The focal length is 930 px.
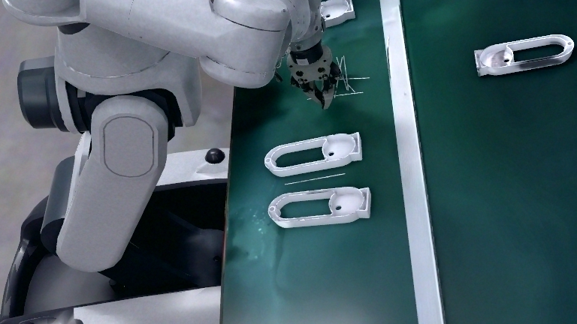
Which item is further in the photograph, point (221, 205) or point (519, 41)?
point (221, 205)

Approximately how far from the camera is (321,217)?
1.503m

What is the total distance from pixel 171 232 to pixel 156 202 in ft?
0.333

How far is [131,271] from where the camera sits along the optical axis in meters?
2.027

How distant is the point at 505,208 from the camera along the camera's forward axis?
144.8 cm

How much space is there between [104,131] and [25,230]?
711 millimetres

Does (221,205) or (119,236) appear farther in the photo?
(221,205)

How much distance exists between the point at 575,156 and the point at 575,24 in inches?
12.60

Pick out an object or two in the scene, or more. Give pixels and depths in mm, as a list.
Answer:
- white rail [414,166]: 1542 mm

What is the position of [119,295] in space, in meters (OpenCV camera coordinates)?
(-0.400, 0.318, 2.205)

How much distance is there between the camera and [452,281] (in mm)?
1385

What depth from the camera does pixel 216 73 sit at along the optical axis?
119.5cm

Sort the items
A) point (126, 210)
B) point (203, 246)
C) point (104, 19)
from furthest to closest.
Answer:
point (203, 246)
point (126, 210)
point (104, 19)

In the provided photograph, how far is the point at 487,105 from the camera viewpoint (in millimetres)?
1606

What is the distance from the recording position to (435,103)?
1.643 meters

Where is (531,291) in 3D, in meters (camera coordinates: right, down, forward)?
(0.350, 0.186, 1.338)

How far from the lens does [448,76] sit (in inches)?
66.11

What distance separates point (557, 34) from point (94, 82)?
2.717 ft
